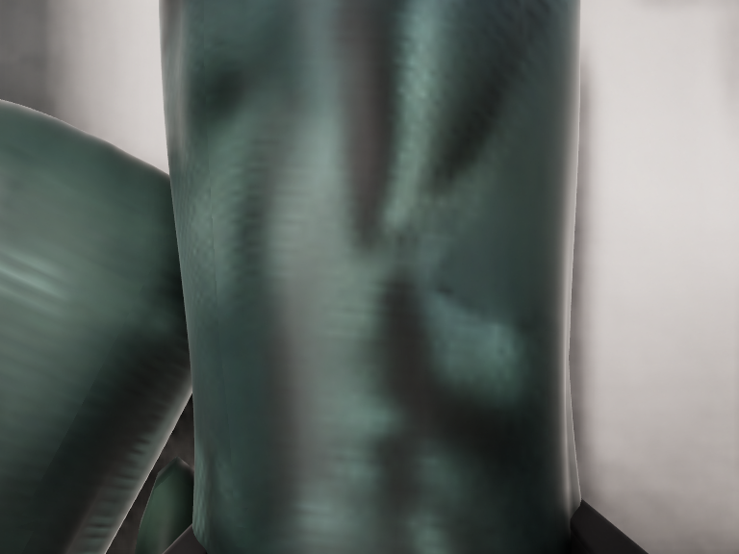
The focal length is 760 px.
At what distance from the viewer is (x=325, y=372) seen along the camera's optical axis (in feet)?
0.274

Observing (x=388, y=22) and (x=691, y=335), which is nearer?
(x=388, y=22)

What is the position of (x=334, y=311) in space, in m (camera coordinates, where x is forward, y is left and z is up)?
(0.084, 0.004, -0.004)

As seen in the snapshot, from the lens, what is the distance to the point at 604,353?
0.139 metres

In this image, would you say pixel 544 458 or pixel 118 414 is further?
pixel 118 414

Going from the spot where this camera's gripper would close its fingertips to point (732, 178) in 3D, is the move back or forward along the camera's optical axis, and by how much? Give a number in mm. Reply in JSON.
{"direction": "forward", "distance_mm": 31}

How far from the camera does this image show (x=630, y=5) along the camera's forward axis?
0.153m

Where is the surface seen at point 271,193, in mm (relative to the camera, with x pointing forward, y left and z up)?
(87, 11, 10)

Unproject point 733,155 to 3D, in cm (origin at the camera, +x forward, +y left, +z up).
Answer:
(14.4, -6.9, 2.3)

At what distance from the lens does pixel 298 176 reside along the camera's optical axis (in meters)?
0.087

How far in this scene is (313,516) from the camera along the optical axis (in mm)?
82

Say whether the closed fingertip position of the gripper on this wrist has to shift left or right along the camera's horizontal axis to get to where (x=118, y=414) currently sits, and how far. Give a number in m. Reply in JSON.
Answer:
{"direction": "left", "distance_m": 0.040}

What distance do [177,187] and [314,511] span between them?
0.047 meters

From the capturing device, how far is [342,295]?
8.4 cm

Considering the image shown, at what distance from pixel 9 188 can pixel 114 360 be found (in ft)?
0.091

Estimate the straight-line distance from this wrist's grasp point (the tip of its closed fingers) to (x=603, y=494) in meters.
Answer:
0.045

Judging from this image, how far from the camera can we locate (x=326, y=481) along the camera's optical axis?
0.270 ft

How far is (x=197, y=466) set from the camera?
0.320ft

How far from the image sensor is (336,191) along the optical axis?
0.086m

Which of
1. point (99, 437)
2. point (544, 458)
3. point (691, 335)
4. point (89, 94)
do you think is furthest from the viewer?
point (89, 94)

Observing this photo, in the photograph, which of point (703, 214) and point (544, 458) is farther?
point (703, 214)

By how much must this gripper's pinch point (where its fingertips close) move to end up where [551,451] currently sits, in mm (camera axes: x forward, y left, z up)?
(-24, -19, 16)

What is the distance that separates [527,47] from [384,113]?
2.3 cm

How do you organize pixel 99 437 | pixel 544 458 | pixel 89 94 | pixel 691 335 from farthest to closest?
pixel 89 94
pixel 691 335
pixel 99 437
pixel 544 458

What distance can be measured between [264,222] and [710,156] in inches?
3.85
